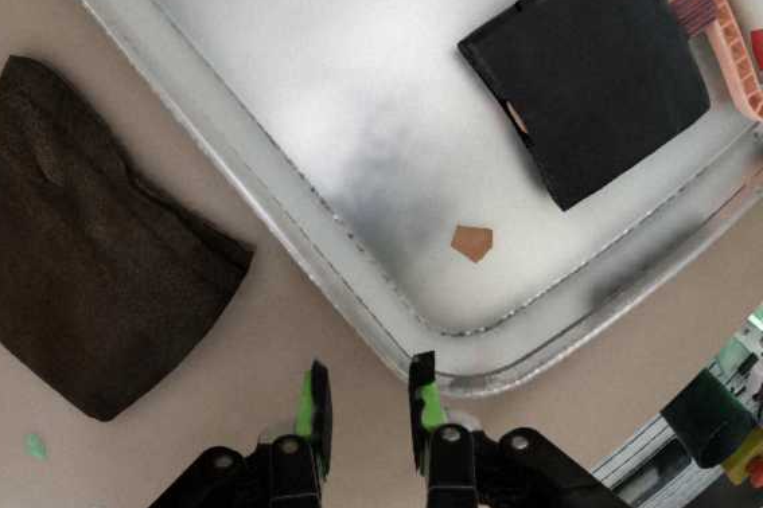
- The dark brown folded cloth near column 27, row 261: does the gripper go up or down in its camera picture to point straight at it?
- Up.
- Can you tell me how I should move the hand, sideways, vertically and forward or back, to get to the brown paper scrap near column 475, row 242, in cm?
- 5 cm to the right; 4 cm up; 5 cm forward.
- The dark brown folded cloth near column 27, row 261, left or right of the fingertips, and how much, in cm?
- 17 cm to the left.
- Based on the wrist camera, what up or down move of the end effector aligns it with point column 315, row 143, in cm?
- 8 cm up.
- Which of point column 654, row 86 and point column 631, row 402 sits nearer to my fingertips?
- Point column 654, row 86.
- would 3 cm of forward travel leave the gripper short of the dark brown folded cloth near column 27, row 261
Write 1 for yes and 0 for no.
- 1
